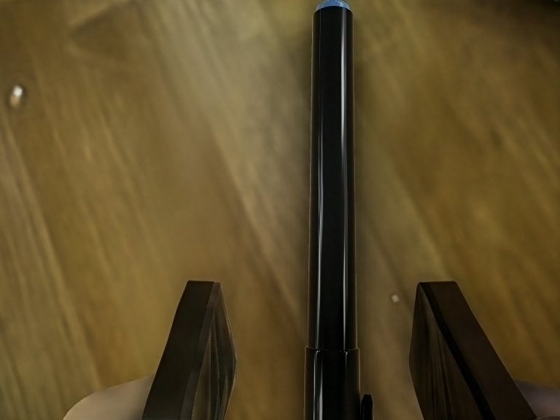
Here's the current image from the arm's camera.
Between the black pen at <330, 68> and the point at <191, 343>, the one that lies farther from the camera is the black pen at <330, 68>.
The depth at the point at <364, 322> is 12.4 centimeters.
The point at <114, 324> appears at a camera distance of 13.3 centimeters.
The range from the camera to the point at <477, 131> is 12.6 centimeters.
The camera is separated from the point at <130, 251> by 13.5 centimeters.
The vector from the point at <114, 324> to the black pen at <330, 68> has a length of 8.7 centimeters.
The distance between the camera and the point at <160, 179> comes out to 13.7 centimeters.
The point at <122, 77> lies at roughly 14.3 centimeters from the camera.
